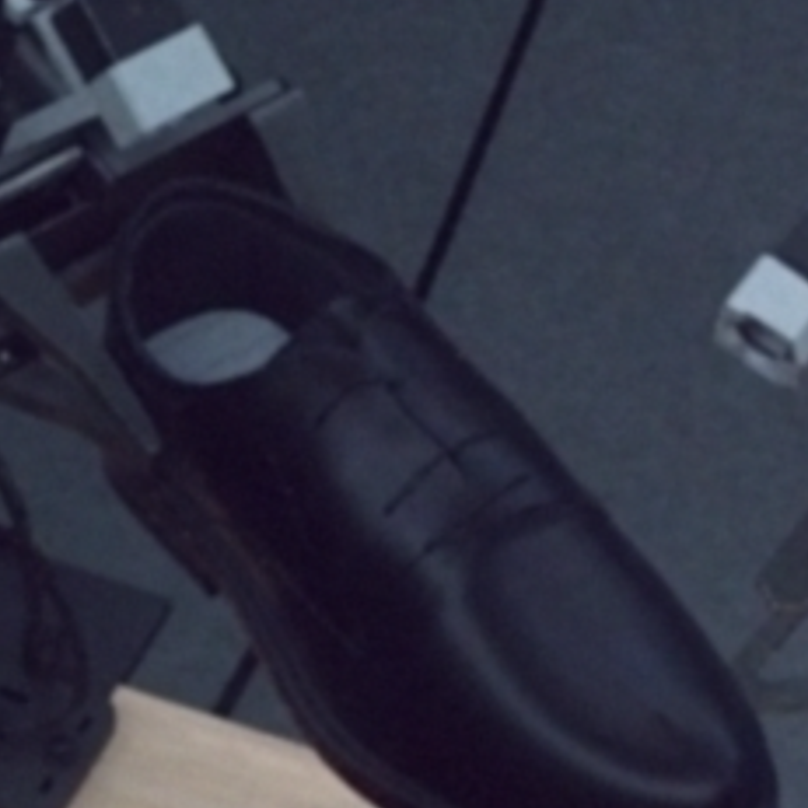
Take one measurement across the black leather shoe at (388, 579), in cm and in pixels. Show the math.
True size ≈ 11.2 cm
Endpoints: (269, 681), (548, 444)
Size in the image = √((548 - 269)² + (681 - 444)²) = 366 px
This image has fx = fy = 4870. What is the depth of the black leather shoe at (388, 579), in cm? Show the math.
Distance from the camera = focal length · true size / size in the image = 4870 · 11.2 / 366 = 149.0 cm
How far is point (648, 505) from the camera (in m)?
3.097
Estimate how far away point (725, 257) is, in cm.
324.5
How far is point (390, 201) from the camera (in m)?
3.244
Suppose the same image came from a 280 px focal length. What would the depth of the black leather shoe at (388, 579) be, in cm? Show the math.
Distance from the camera = focal length · true size / size in the image = 280 · 11.2 / 366 = 8.6 cm
